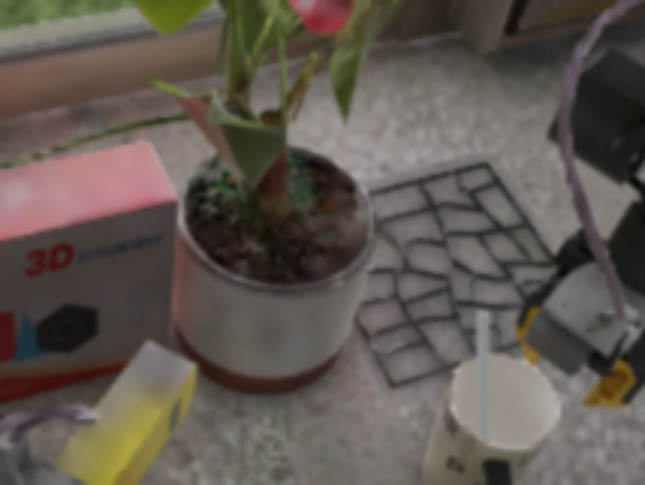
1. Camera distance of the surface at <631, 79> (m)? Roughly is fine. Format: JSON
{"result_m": 0.71}
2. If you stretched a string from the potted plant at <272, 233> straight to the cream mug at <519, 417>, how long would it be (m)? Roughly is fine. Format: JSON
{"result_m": 0.26}
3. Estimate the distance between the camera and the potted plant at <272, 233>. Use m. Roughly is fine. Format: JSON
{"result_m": 0.91}
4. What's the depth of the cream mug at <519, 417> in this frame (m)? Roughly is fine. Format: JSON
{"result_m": 0.93}
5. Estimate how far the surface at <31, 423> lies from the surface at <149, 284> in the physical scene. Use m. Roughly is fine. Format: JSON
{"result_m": 0.34}
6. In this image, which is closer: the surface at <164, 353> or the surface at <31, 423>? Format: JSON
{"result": "surface at <31, 423>"}
